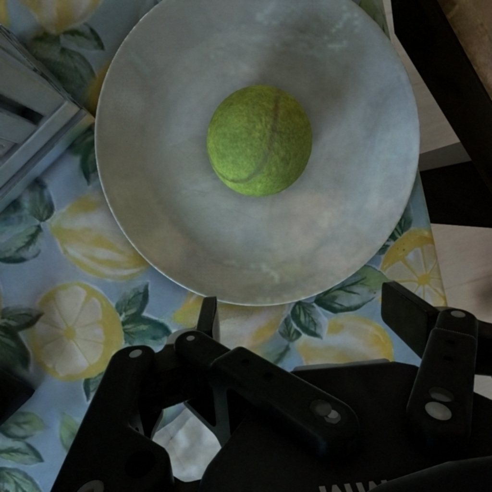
Going 3 cm along the direction the fingers point: short of the point at (44, 469) still? Yep.
left/right + up/down from the tool axis to the point at (44, 469)
Measure in centimeters. 20 cm to the left, 18 cm down.
Shift needed to aim at the green ball located at (261, 147), excluding any forward motion in centimeters? 2 cm to the left, 8 cm up.
In the gripper's own frame, what is the left/right and up/down move toward the point at (369, 325) in centimeters? 8 cm to the right, 6 cm down.
Which way to the point at (80, 16) from the tool tip, left or right? Left.
How far forward along the tool axis does the point at (80, 16) sit relative to the gripper's fingertips in centimeters? 10 cm.
